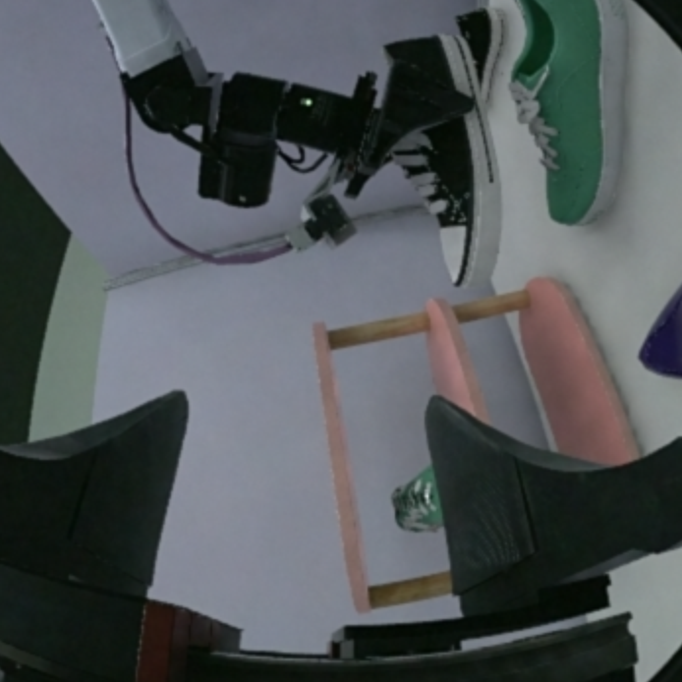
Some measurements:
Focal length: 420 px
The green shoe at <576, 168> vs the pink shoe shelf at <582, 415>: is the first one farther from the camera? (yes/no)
no

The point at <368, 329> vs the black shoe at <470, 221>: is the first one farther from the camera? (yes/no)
yes

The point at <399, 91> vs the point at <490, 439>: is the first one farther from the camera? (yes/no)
yes

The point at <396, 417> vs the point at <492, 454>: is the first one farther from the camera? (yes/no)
yes

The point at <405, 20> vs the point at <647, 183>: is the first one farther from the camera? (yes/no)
yes

